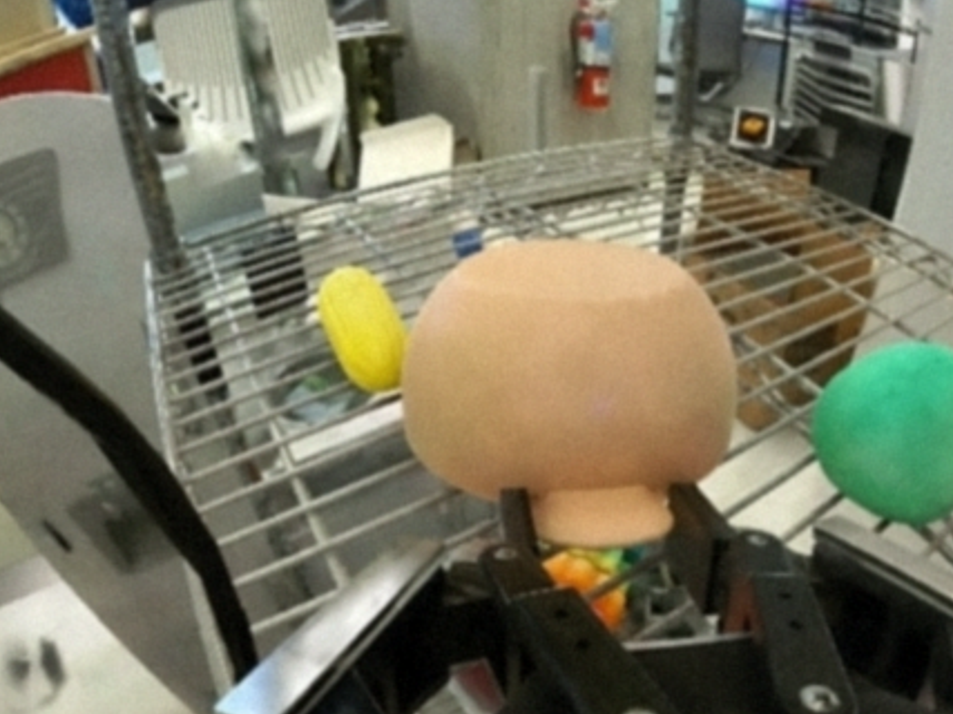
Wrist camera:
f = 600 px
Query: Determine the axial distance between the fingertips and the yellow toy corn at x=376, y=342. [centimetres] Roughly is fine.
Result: Around 8 centimetres forward.
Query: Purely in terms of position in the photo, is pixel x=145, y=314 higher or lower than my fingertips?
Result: Pixel x=145, y=314 is higher in the photo.
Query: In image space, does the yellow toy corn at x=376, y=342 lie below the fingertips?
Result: No.
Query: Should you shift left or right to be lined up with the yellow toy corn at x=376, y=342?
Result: Should be left.
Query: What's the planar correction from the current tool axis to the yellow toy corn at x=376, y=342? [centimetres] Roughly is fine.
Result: The gripper should go 7 centimetres left and 4 centimetres up.
